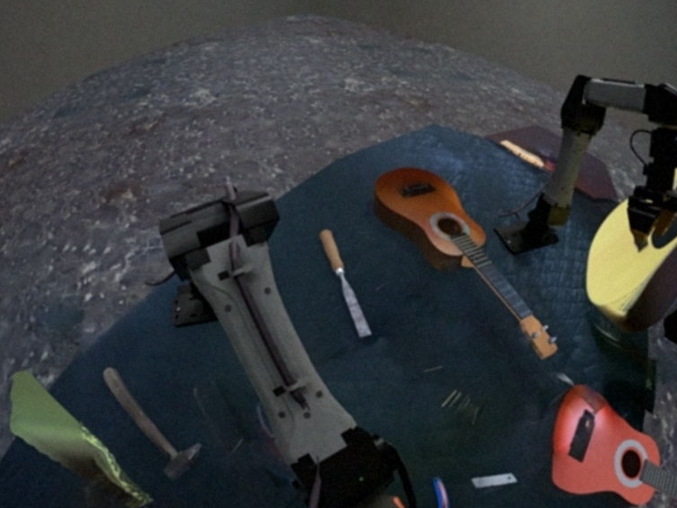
The wooden handled steel chisel @ column 328, row 241 appears at a camera distance of 78 centimeters.
The segment joining the wooden handled steel chisel @ column 328, row 241 and the small orange guitar @ column 444, row 243 has a length of 26 centimeters.
The image puts the small orange guitar @ column 444, row 243 at a depth of 75 centimeters.
